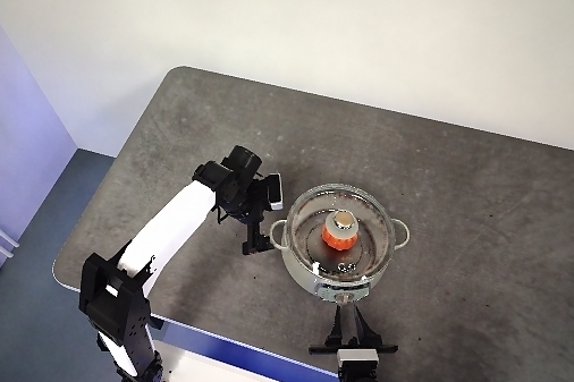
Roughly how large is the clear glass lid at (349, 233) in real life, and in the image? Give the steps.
Actual span ≈ 23.4 cm
Edge pixels: (286, 233), (394, 233)
Span in the image = 394 - 286 = 108 px
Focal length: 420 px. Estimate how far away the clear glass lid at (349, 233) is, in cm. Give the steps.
Distance = focal length × actual span / span in the image = 420 × 23.4 / 108 = 91.0 cm
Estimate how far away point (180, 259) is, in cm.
103.1
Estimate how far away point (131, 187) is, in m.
1.14
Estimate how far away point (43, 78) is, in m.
1.72
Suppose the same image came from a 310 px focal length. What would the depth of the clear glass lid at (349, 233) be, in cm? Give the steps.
Distance = focal length × actual span / span in the image = 310 × 23.4 / 108 = 67.2 cm
